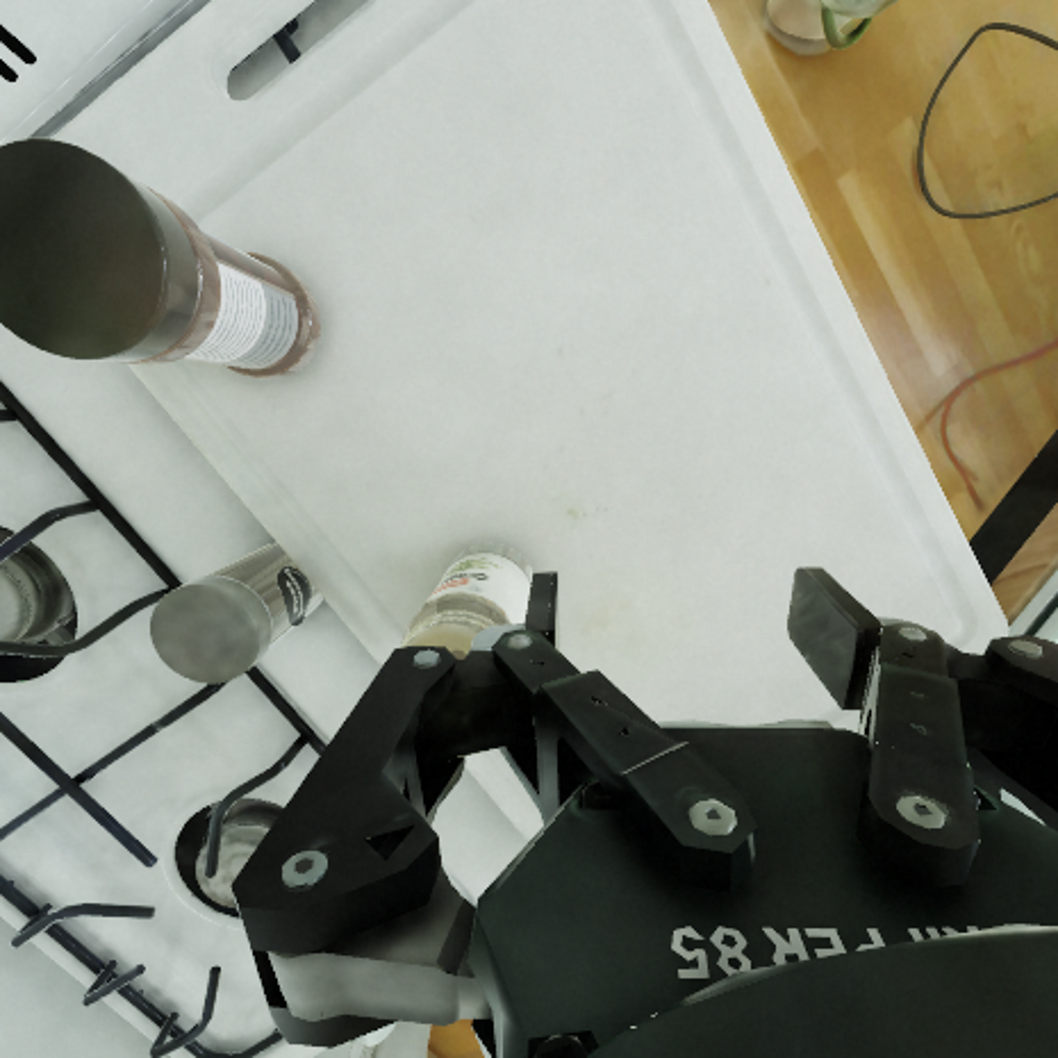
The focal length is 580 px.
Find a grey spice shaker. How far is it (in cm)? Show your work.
Position in the image: (249, 569)
Endpoints: (242, 557), (299, 625)
Size in pixels = sqrt((299 - 242)^2 + (625 - 557)^2) = 89 px
Physical size ≈ 4.1 cm
Depth = focal length * physical size / size in pixels = 580 * 4.1 / 89 = 26.7 cm
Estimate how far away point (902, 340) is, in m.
1.204
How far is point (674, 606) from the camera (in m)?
0.302
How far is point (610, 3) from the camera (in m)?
0.233
